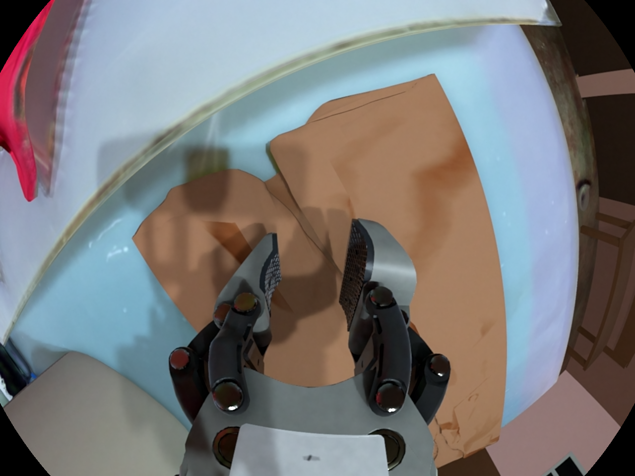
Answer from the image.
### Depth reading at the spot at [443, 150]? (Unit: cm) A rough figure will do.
14 centimeters

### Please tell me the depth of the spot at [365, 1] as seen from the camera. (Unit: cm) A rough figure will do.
7 centimeters

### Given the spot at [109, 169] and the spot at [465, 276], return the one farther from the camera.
The spot at [465, 276]

